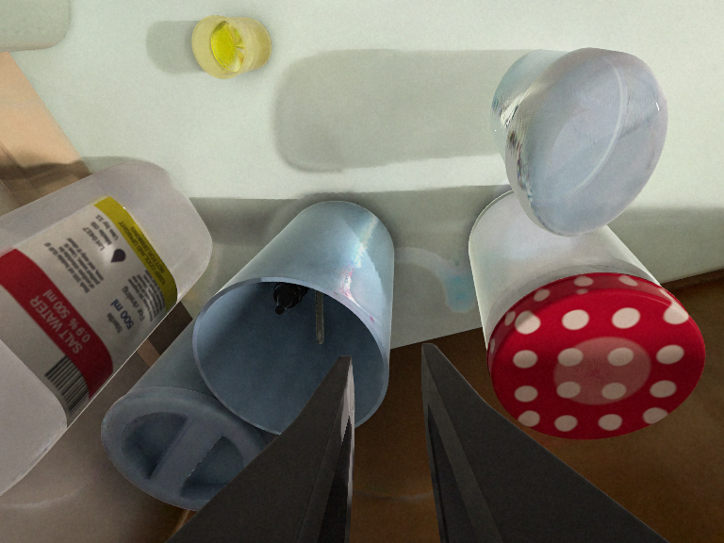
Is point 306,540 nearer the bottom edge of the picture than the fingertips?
Yes
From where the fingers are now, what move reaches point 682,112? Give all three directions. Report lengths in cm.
15.7 centimetres right, 3.3 centimetres up, 15.6 centimetres forward
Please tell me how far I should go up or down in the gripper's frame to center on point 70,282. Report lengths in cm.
1.8 centimetres down
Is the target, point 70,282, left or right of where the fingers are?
Left
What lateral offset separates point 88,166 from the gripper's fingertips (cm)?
18.8 centimetres left
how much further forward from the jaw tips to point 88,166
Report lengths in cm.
19.0 centimetres
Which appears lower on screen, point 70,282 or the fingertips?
The fingertips
